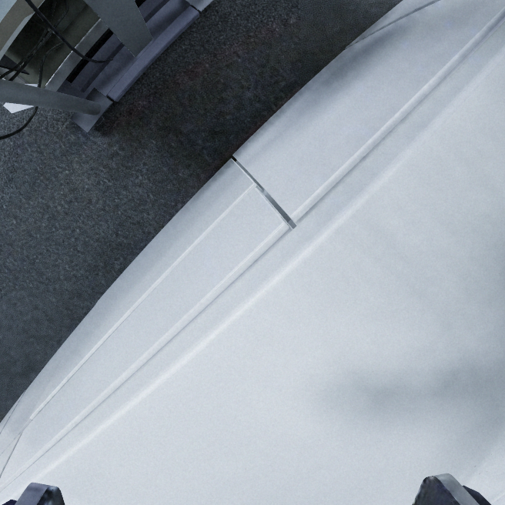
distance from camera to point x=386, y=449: 0.238 m.
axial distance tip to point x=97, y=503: 0.175 m.
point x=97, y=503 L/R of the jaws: Left.
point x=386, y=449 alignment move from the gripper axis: 0.141 m to the right; 0.112 m down.
